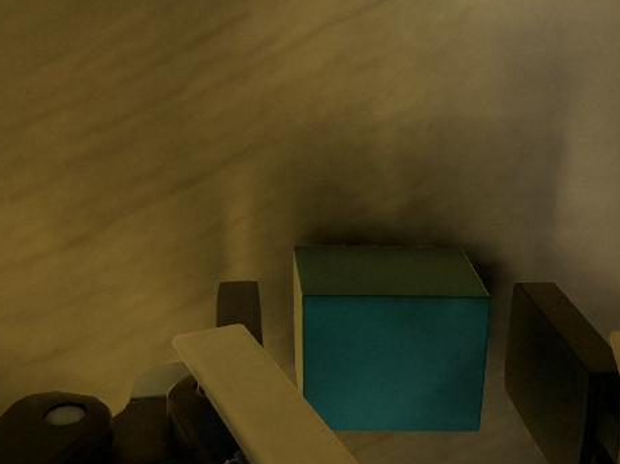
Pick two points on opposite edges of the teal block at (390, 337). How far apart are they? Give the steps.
Actual size ~ 3.3 cm
Edge pixels: (295, 337), (487, 339)
Size in pixels = sqrt((487 - 295)**2 + (339 - 337)**2) = 192 px
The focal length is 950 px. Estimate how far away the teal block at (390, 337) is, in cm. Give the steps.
Depth = focal length * actual size / size in pixels = 950 * 3.3 / 192 = 16.3 cm
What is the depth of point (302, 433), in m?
0.100
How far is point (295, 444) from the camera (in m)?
0.098
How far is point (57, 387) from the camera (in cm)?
19.1
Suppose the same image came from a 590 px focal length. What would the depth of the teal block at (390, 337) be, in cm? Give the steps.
Depth = focal length * actual size / size in pixels = 590 * 3.3 / 192 = 10.1 cm
